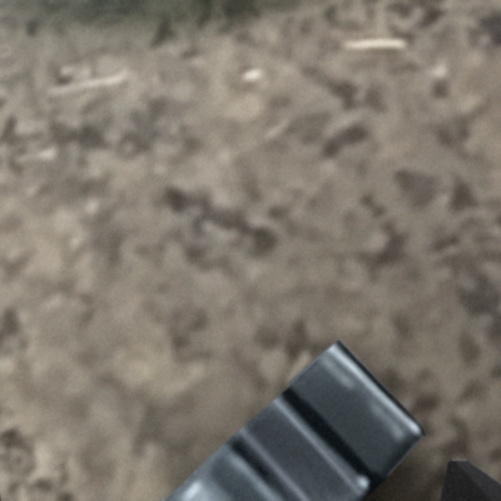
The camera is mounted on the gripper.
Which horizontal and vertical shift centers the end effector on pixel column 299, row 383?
1.6 cm to the right, 0.4 cm up

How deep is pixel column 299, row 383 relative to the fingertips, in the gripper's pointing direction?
roughly 2.2 cm

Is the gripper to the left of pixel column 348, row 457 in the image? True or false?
true

